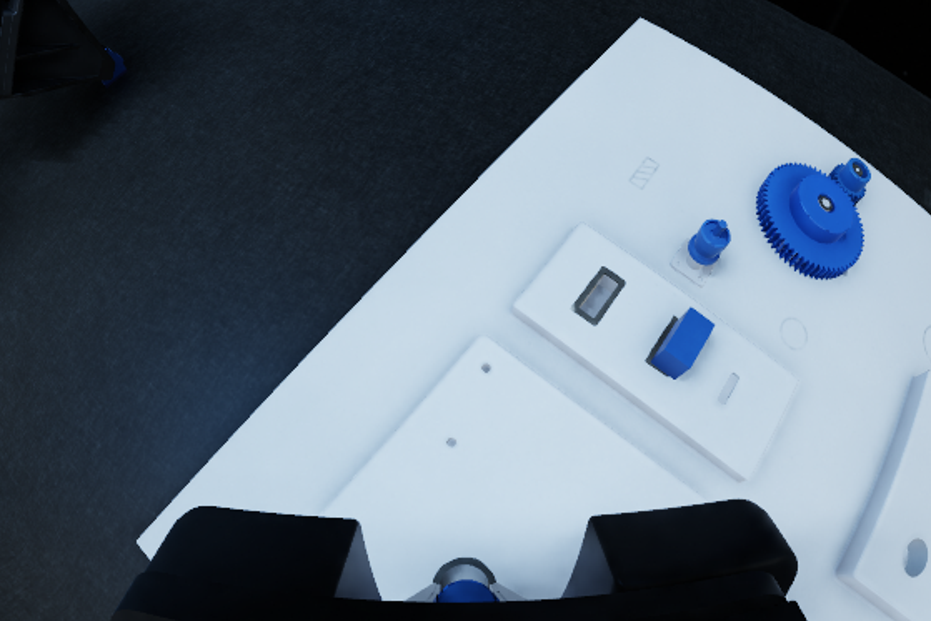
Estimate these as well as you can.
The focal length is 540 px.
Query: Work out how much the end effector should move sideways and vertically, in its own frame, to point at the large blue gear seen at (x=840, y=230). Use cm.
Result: right by 17.5; up by 9.3
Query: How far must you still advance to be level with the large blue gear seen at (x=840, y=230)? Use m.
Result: 0.098
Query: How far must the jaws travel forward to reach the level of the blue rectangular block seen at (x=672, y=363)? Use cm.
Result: 6.0
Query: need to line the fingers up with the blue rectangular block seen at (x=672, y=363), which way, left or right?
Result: right
